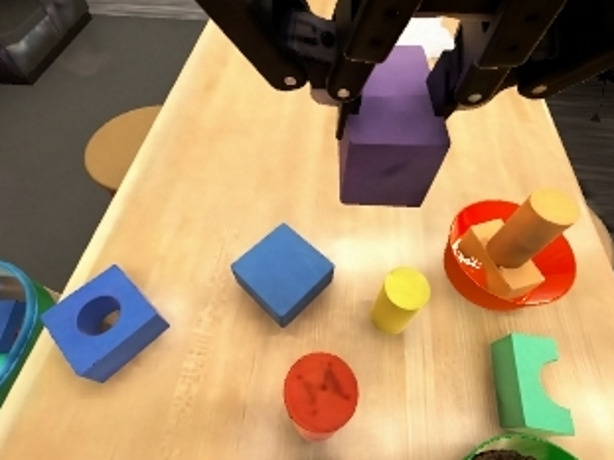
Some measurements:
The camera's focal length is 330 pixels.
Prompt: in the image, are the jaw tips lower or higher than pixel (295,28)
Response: Lower.

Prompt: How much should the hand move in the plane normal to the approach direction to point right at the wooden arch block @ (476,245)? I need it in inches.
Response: Right by 5.6 inches / down by 1.4 inches.

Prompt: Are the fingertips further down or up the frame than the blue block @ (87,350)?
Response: Up.

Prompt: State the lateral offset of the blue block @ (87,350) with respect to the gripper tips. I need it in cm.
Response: Left by 22.4 centimeters.

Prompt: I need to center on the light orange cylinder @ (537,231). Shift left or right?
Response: Right.

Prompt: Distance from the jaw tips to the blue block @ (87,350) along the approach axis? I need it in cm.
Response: About 14.0 centimeters.

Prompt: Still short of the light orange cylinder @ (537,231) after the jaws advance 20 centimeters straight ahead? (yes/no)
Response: No.

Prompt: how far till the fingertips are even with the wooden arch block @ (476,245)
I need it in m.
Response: About 0.191 meters.

